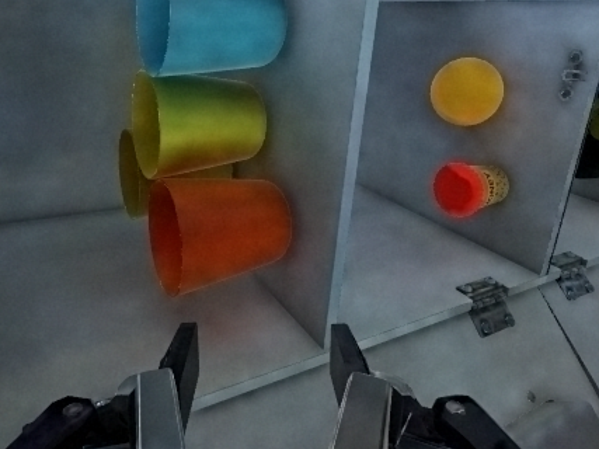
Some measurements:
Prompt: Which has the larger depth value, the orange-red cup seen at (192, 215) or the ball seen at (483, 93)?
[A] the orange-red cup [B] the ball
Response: B

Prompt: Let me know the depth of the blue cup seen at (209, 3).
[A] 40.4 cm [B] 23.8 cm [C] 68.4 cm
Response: B

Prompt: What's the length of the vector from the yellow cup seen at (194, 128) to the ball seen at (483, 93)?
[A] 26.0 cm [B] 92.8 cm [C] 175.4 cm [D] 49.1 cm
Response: A

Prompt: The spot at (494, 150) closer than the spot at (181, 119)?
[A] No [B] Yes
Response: A

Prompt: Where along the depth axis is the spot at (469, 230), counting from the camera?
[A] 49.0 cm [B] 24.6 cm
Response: A

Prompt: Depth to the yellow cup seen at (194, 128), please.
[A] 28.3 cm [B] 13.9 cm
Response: A

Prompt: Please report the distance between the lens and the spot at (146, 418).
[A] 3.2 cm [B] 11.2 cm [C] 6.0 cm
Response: B

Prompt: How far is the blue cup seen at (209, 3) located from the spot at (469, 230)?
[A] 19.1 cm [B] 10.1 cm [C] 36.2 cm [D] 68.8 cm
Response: C

